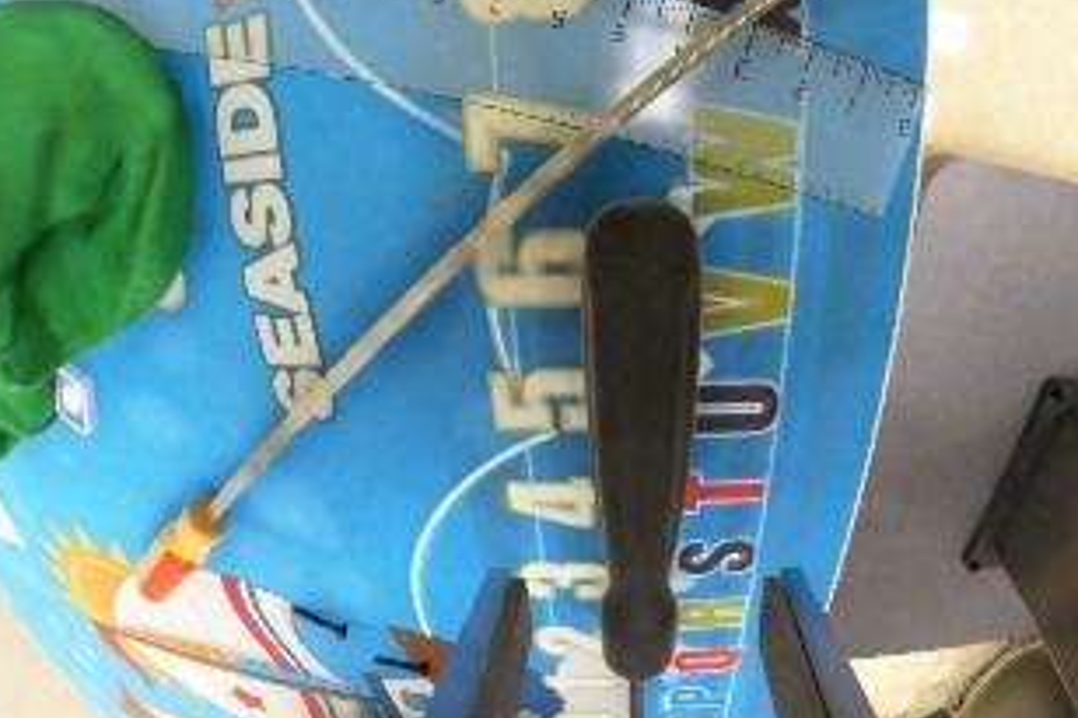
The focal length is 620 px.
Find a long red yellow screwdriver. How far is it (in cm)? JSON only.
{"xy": [166, 565], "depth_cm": 12.7}
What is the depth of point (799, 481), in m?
0.13
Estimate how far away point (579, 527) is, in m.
0.13
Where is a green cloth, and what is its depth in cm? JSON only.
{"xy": [40, 243], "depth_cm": 8.4}
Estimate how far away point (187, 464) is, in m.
0.13
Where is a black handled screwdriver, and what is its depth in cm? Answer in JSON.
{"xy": [642, 344], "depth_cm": 9.3}
